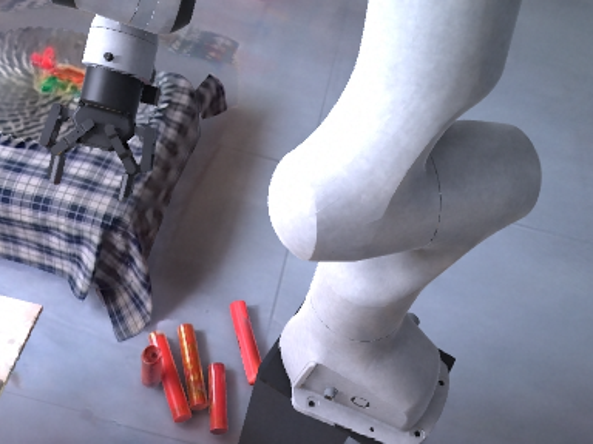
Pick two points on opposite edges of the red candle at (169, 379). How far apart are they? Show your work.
Real size ≈ 19.5 cm
Edges: (154, 331), (183, 420)
Size in pixels = √((183 − 154)² + (420 − 331)²) = 94 px
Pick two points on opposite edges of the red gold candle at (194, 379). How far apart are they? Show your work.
Real size ≈ 18.4 cm
Edges: (184, 323), (200, 410)
Size in pixels = √((200 − 184)² + (410 − 323)²) = 88 px
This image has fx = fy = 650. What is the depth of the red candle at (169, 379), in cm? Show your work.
Distance = focal length × real size / size in pixels = 650 × 19.5 / 94 = 134.8 cm
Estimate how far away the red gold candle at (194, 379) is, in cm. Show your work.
Distance = focal length × real size / size in pixels = 650 × 18.4 / 88 = 135.9 cm
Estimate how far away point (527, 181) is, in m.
0.568
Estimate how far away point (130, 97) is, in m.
0.833
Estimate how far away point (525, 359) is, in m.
1.494
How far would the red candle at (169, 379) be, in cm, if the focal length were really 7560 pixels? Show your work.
Distance = focal length × real size / size in pixels = 7560 × 19.5 / 94 = 1568.3 cm
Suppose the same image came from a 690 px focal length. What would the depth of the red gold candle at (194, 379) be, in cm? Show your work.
Distance = focal length × real size / size in pixels = 690 × 18.4 / 88 = 144.3 cm
